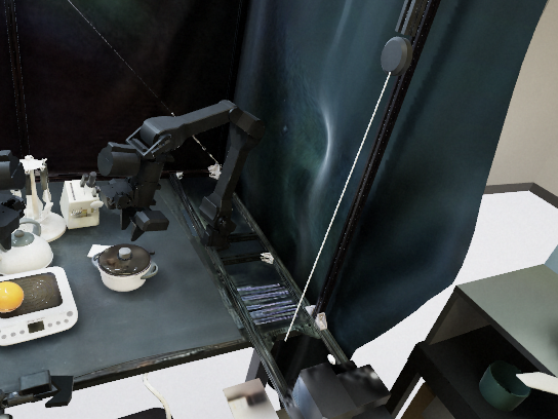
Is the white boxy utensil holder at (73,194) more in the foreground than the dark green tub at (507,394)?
No.
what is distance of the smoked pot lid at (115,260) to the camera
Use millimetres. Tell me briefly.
It's 998 mm away.
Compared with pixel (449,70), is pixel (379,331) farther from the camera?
Yes.
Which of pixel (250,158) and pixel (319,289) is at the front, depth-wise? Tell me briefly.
pixel (319,289)
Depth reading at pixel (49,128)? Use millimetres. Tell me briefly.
I'd say 1261 mm.
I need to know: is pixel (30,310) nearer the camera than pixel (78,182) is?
Yes.
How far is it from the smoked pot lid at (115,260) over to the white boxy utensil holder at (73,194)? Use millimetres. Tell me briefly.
approx 256 mm
